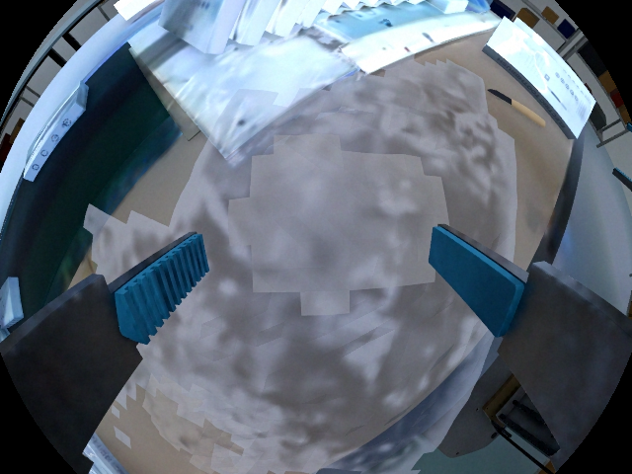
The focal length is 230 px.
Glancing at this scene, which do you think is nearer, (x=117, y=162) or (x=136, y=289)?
(x=136, y=289)

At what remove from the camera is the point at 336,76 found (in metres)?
0.199

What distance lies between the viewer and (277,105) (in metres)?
0.194

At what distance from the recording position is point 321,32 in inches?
8.26

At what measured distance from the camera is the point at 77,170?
0.205 m

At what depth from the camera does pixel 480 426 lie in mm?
429

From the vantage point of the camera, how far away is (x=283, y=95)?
0.643 ft

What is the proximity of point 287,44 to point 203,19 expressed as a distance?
114 millimetres

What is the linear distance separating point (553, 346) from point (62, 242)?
1.479ft

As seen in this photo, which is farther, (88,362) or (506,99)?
(506,99)

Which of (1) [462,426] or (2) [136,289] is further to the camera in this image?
(1) [462,426]

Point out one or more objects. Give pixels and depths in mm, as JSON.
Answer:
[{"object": "white product box", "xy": [513, 65], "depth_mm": 192}]

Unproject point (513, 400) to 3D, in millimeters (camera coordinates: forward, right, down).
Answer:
(388, 599, 495)

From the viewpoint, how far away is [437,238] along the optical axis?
7.9 cm

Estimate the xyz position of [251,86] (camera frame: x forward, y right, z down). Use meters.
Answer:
(0.199, -0.067, -0.157)

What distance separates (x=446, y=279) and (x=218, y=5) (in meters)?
0.322

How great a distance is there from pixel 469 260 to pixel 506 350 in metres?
0.029

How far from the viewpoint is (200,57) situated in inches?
8.34
